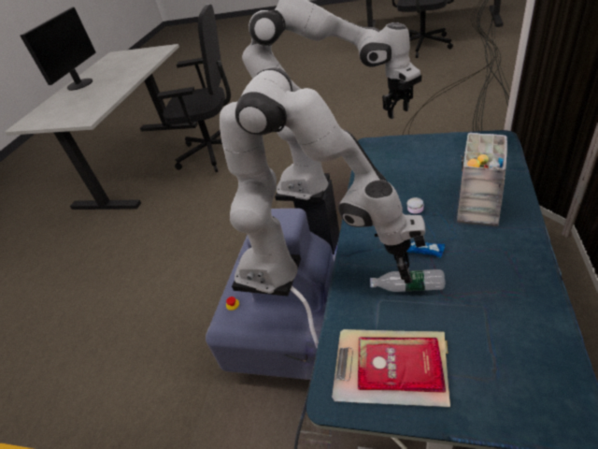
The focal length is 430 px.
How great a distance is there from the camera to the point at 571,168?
7.024ft

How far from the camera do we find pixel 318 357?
125.5 cm

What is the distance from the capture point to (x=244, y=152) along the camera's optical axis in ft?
3.722

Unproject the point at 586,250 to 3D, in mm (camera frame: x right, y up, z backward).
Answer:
(1410, -126, -2125)

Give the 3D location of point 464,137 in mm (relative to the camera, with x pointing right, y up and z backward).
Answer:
(753, 397, -1966)

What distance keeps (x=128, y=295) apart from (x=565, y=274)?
7.890 feet

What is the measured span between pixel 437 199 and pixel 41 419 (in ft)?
6.844

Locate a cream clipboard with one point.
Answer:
[343, 385]

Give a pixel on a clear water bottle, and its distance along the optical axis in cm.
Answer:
[387, 280], 135.2 cm

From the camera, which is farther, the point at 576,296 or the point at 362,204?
the point at 576,296

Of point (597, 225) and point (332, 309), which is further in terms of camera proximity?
point (597, 225)

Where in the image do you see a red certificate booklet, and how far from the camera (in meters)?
(388,353), 1.214 meters

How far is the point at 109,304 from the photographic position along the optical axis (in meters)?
2.572

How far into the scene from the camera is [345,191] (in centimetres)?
298.9

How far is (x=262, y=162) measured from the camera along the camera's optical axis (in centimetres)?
118.4

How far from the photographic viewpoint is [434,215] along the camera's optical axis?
5.301 ft

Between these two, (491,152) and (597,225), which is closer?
(491,152)

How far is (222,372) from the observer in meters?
2.090

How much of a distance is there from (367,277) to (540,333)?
520mm

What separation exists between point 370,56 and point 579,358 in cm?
112.7

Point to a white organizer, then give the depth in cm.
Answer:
(479, 185), 143.2 cm
